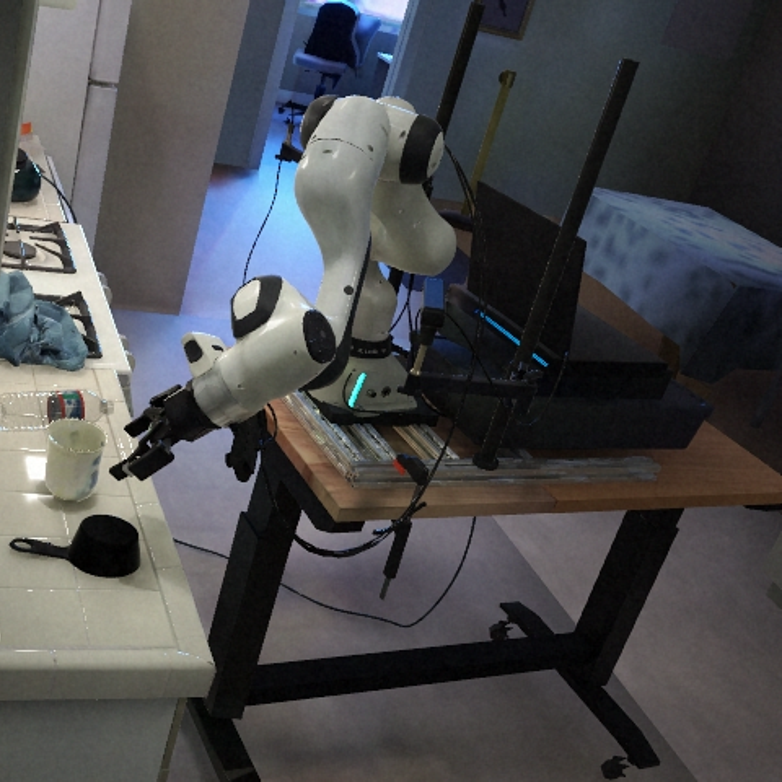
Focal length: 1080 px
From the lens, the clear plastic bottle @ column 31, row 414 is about 1.7 meters away.
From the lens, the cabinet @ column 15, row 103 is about 1.0 meters away.
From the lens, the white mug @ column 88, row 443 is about 1.6 meters away.
